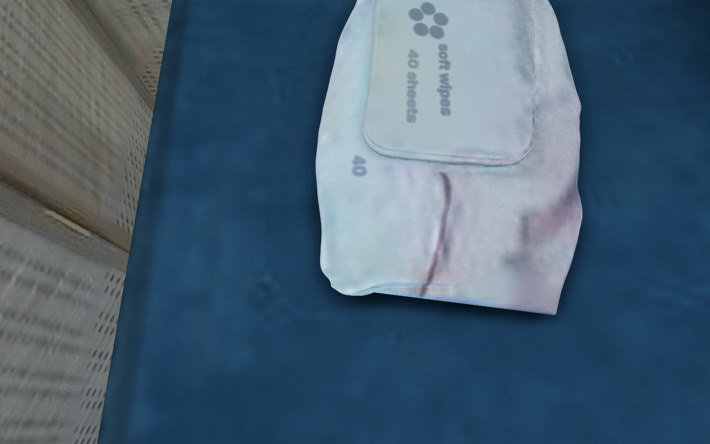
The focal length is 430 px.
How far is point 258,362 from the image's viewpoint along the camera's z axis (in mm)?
158

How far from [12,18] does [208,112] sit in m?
0.618

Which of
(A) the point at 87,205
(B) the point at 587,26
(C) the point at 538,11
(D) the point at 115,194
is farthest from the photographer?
(D) the point at 115,194

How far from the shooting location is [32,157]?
1.796ft

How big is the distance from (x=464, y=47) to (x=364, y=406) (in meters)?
0.142

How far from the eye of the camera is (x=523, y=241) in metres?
0.143

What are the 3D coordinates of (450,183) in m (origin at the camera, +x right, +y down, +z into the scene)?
(0.033, -0.013, 0.148)

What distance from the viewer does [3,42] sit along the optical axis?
0.570 m

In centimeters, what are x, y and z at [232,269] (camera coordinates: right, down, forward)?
(-5.0, 1.9, 17.5)

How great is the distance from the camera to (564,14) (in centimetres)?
21.6

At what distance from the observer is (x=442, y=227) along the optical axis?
145mm

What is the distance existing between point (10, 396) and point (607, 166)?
69.8cm

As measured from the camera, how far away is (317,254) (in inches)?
6.86

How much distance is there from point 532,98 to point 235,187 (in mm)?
127

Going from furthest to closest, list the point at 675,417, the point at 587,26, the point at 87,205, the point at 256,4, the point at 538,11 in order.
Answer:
1. the point at 87,205
2. the point at 256,4
3. the point at 587,26
4. the point at 538,11
5. the point at 675,417

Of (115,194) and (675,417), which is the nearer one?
(675,417)

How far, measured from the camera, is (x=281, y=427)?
0.148 meters

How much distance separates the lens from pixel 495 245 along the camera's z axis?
143 millimetres

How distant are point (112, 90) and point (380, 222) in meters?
0.917

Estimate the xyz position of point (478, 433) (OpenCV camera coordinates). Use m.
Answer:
(0.041, 0.070, 0.141)

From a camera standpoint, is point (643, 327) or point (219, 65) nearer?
point (643, 327)

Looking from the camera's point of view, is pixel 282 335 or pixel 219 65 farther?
pixel 219 65

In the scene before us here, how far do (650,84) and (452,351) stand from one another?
15.1cm
